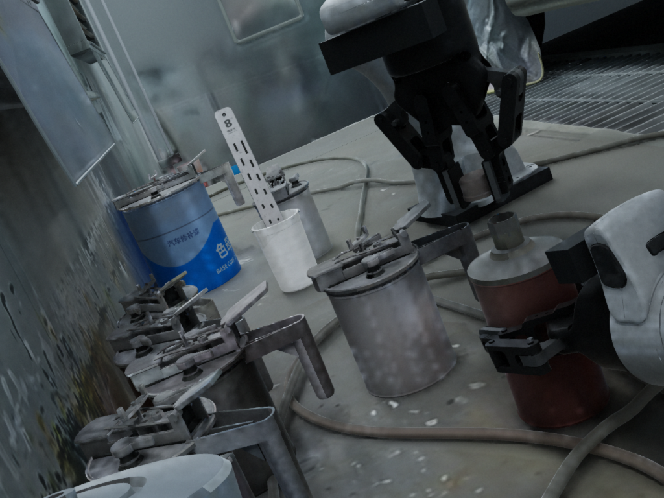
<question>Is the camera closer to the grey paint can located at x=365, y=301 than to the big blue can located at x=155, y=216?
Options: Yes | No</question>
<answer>Yes</answer>
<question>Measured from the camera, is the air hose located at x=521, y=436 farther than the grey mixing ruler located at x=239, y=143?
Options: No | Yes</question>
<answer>No</answer>
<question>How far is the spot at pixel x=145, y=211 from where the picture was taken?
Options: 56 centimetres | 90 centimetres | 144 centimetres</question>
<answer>144 centimetres</answer>
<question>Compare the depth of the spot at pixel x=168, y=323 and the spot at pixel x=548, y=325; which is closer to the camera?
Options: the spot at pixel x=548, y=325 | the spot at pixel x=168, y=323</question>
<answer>the spot at pixel x=548, y=325</answer>
